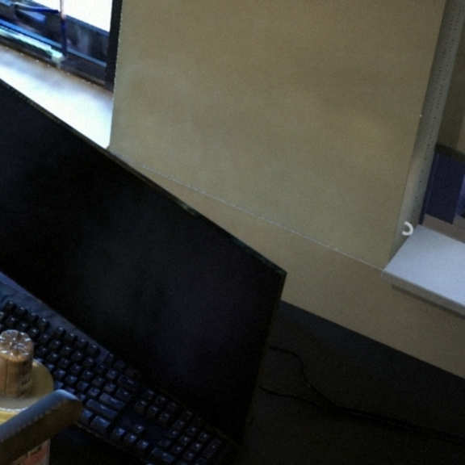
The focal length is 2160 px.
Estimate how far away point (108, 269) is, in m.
2.876
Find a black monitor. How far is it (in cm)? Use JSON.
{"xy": [145, 258], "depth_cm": 281.2}
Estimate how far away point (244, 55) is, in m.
3.092
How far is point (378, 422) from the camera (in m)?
3.006
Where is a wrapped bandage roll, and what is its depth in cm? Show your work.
Pixel: (12, 355)
Edges: (11, 397), (14, 330)
Apparent span = √((14 - 11)² + (397 - 330)²) = 67 px
Real span ≈ 8.7 cm
Depth = focal length · real span / apparent span = 2160 · 8.7 / 67 = 280.5 cm
